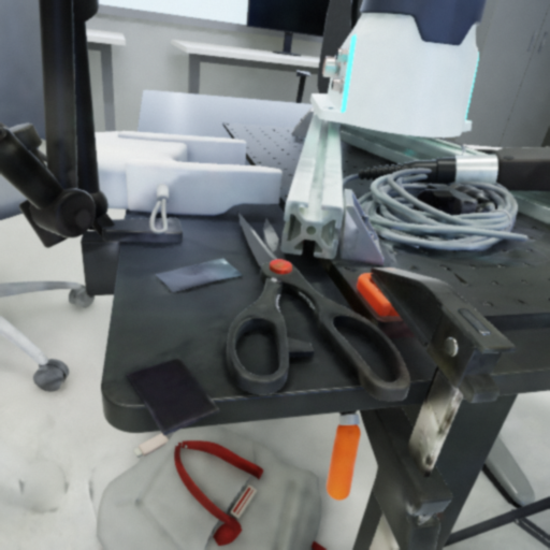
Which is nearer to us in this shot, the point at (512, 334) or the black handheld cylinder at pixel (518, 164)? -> The point at (512, 334).
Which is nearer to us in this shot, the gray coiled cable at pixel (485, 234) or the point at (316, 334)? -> The point at (316, 334).
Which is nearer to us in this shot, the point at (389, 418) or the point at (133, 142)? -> The point at (389, 418).
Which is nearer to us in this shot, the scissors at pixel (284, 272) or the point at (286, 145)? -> The scissors at pixel (284, 272).
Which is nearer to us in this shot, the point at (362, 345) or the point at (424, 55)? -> The point at (362, 345).
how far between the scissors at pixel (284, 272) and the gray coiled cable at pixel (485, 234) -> Just about 15.5 cm.
